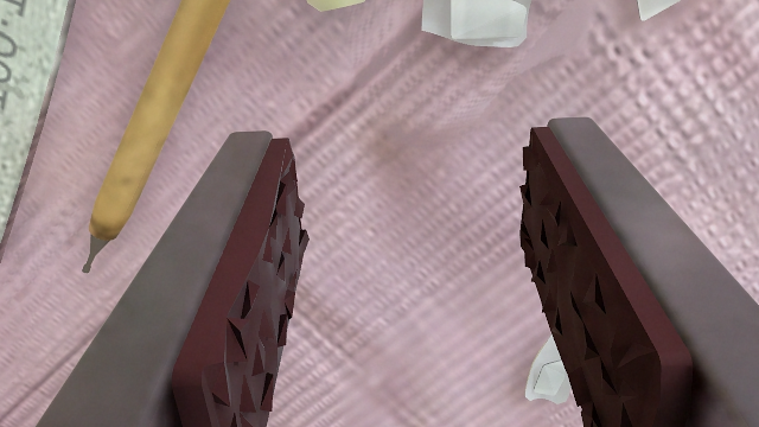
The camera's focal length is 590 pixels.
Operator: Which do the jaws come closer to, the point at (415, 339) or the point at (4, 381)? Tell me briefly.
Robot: the point at (415, 339)
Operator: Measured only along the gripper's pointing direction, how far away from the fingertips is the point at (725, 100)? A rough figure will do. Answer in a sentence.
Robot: I'd say 5 cm.
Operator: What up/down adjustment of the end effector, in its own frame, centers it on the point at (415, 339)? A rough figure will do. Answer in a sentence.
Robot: Move 6 cm down.
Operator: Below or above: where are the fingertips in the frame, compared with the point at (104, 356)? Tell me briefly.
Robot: In the frame, the fingertips are above the point at (104, 356).
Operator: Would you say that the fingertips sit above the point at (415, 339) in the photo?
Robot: Yes.
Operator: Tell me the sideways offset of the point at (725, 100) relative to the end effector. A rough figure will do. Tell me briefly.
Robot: Close to 7 cm to the right.
